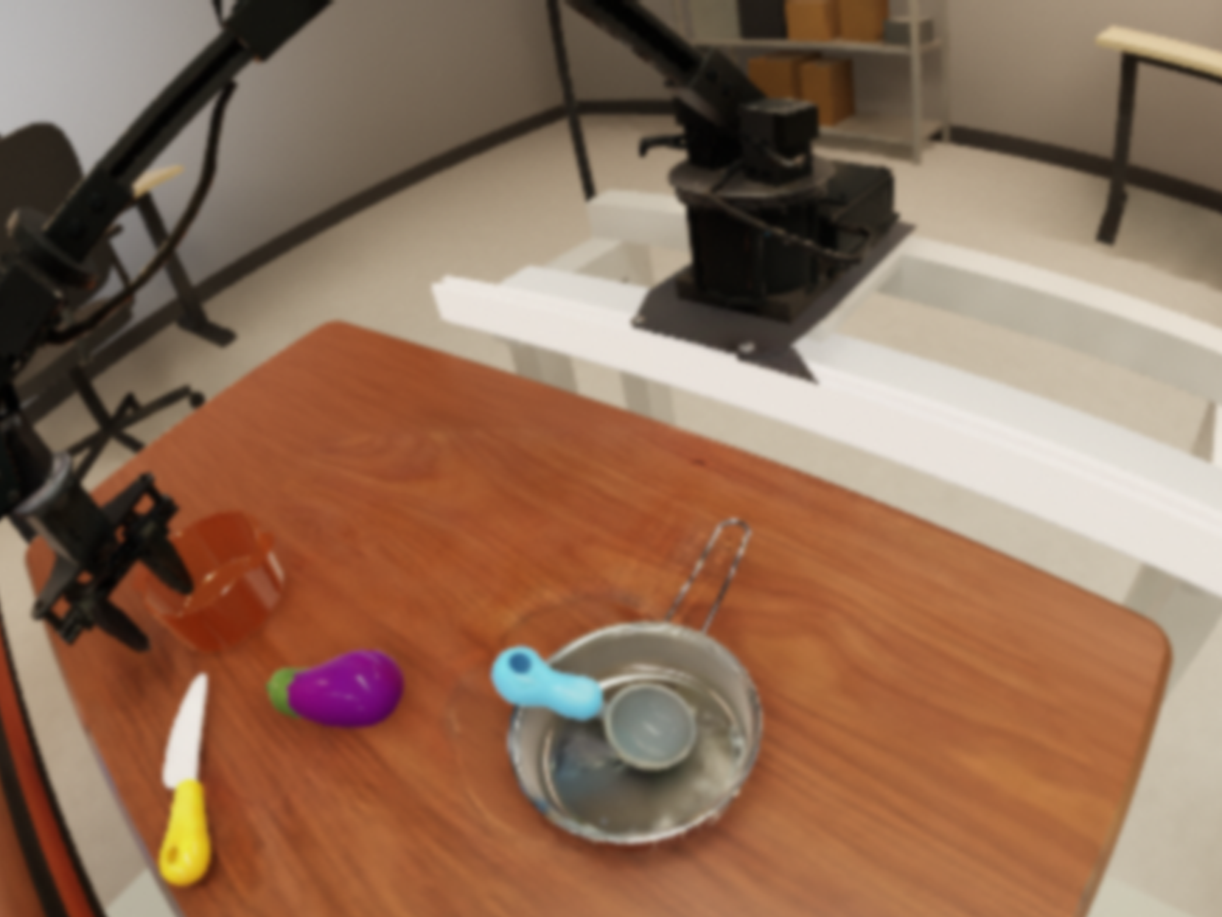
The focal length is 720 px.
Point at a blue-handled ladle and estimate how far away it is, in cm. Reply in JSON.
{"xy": [646, 738], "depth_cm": 29.2}
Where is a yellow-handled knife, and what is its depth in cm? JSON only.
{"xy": [183, 750], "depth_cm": 32.2}
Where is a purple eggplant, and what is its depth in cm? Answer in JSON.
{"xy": [357, 699], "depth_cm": 31.6}
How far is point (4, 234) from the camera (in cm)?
128.9
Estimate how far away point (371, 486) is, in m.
0.459
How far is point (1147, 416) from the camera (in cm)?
135.2
